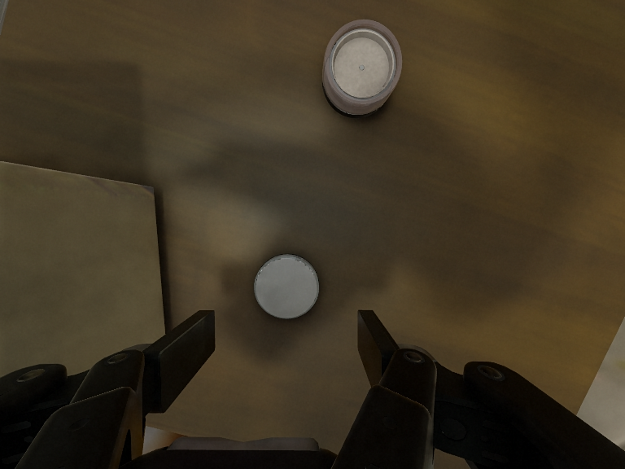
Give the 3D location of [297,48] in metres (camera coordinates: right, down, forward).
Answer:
(-0.013, -0.155, 0.165)

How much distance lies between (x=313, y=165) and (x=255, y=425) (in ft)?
0.859

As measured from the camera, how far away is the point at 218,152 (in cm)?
17.2

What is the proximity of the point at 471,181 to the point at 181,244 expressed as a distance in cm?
27.0

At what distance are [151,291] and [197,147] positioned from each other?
0.126 metres

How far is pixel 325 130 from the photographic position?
172 mm

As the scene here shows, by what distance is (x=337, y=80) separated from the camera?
0.152m

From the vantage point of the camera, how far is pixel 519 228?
0.611ft

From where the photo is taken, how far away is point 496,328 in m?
0.196

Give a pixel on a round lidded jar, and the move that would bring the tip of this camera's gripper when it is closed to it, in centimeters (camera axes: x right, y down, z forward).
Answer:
[364, 70], offset (5.4, -17.4, 3.6)

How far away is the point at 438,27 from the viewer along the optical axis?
16.6cm

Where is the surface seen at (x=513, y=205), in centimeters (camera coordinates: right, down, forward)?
(18.6, -2.7, 18.4)

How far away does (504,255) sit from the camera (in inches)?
7.42

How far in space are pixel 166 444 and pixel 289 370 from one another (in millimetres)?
149

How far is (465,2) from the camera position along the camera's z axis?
0.540 ft

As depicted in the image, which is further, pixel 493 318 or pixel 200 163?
pixel 493 318

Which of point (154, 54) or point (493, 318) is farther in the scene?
point (493, 318)

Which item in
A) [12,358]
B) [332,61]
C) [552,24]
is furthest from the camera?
[552,24]
